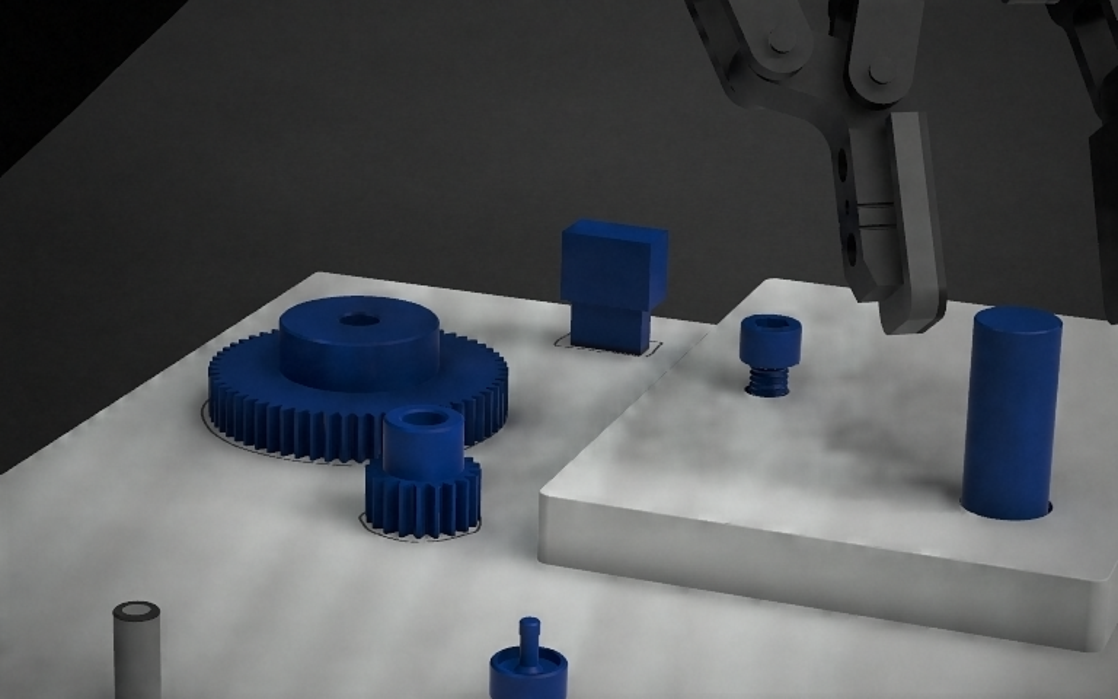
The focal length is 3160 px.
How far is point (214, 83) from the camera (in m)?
0.96
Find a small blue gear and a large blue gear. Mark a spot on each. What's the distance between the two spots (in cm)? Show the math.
Small blue gear: pixel (428, 488), depth ≈ 59.3 cm
Large blue gear: pixel (296, 411), depth ≈ 63.1 cm
Offset in the image plane ≈ 3.1 cm
Depth offset = 63.1 − 59.3 = 3.8 cm
Distance = √(offset in the image plane² + depth offset²) = √(3.1² + 3.8²) = 4.9 cm
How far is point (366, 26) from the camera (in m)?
1.04
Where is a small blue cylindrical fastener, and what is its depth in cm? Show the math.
Position in the image: (763, 332)
Edges: (770, 314), (770, 397)
Span in the image = 397 − 314 = 83 px
Real span ≈ 1.7 cm
Depth = focal length × real span ÷ span in the image = 3160 × 1.7 ÷ 83 = 64.7 cm
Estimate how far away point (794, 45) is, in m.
0.57
